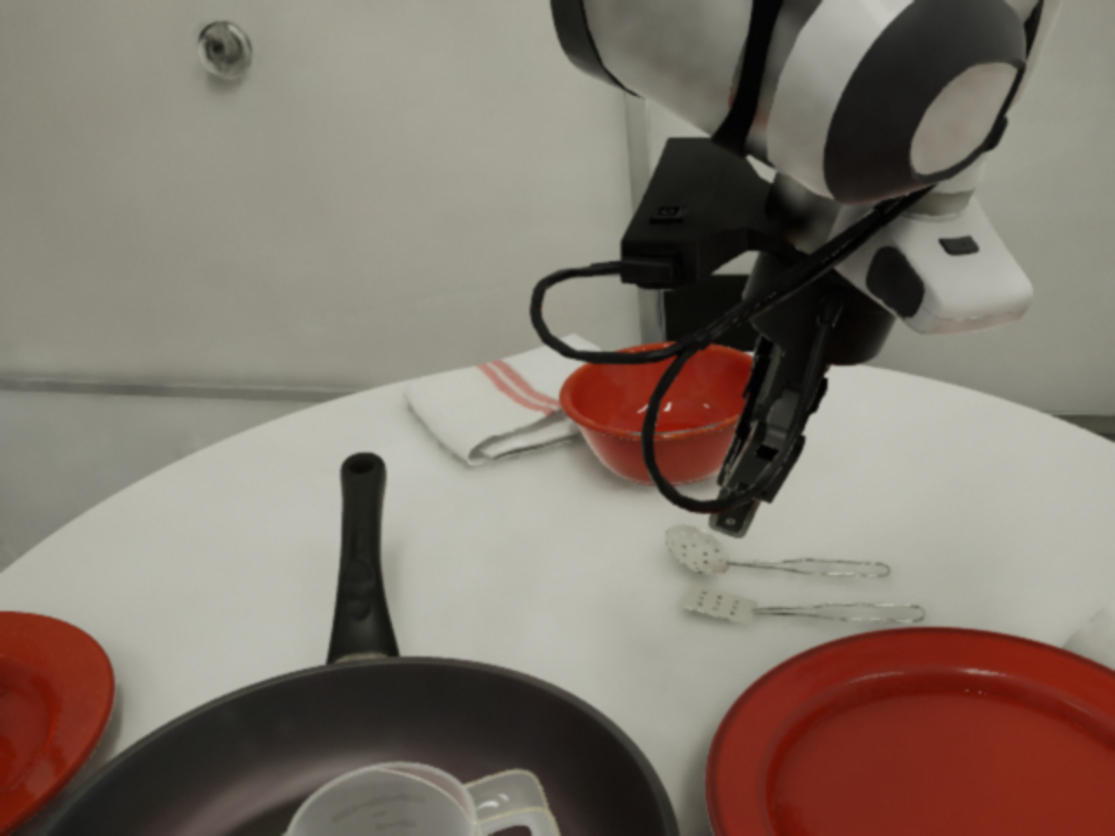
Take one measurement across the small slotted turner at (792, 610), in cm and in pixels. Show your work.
Actual size ≈ 14.4 cm
Edges: (684, 600), (916, 623)
Size in the image = √((916 - 684)² + (623 - 600)²) = 233 px
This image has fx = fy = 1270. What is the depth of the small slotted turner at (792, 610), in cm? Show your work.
Depth = focal length × actual size / size in the image = 1270 × 14.4 / 233 = 78.5 cm
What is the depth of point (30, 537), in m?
1.751
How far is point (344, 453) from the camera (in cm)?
107.1
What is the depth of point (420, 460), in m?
1.047
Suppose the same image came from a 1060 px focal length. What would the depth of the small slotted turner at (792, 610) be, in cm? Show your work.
Depth = focal length × actual size / size in the image = 1060 × 14.4 / 233 = 65.5 cm
